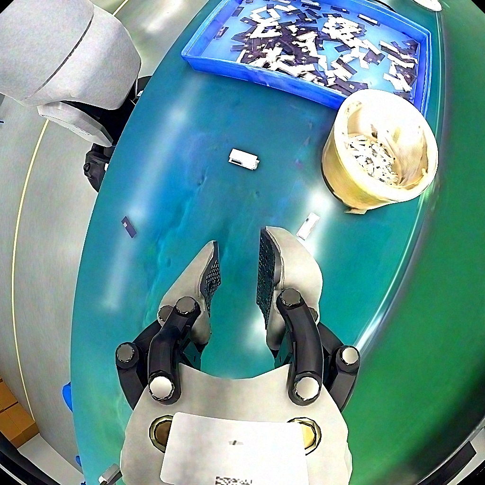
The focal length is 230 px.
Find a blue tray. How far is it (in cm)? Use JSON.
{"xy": [200, 48], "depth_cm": 26.1}
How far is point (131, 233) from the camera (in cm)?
30.8
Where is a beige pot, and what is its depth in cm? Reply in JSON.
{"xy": [339, 175], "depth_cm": 19.8}
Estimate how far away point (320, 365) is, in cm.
6.0
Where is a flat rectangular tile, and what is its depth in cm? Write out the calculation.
Pixel: (310, 226)
Endpoints: (300, 237), (315, 214)
Size in the image = sqrt((315 - 300)**2 + (237 - 214)**2) = 27 px
True size ~ 3.3 cm
Depth = focal length * true size / size in the image = 230 * 3.3 / 27 = 28.1 cm
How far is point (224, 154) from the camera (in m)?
0.28
